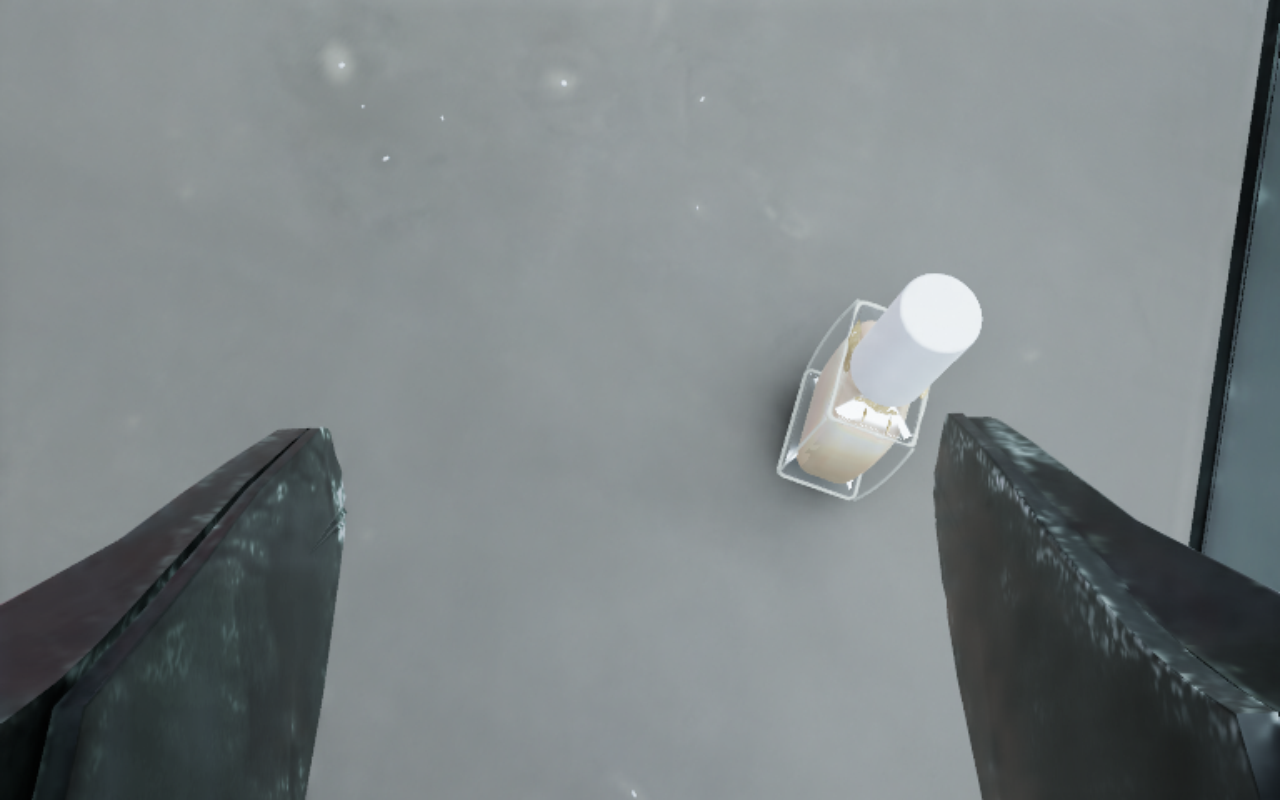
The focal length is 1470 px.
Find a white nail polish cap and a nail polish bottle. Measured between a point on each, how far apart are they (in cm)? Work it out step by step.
White nail polish cap: pixel (915, 345), depth ≈ 25.1 cm
Nail polish bottle: pixel (830, 437), depth ≈ 28.0 cm
Gap across the image ≈ 2.0 cm
Depth gap = 28.0 - 25.1 = 2.9 cm
Distance = √(gap across the image² + depth gap²) = √(2.0² + 2.9²) = 3.5 cm
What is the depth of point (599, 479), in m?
0.302
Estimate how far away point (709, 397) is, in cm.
31.2
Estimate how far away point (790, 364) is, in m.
0.318
